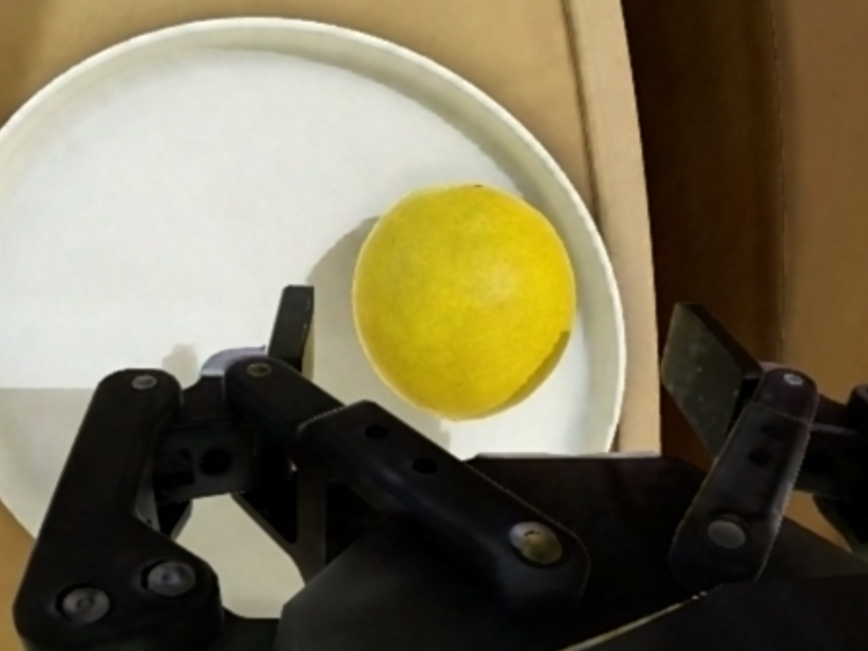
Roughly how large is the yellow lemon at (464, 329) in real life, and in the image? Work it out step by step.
Real size: about 6.8 cm
Endpoints: (464, 183), (464, 421)
Size in the image = 421 - 183 = 238 px
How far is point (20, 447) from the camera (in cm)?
28.5
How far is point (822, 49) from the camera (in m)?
0.254
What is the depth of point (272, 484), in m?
0.122
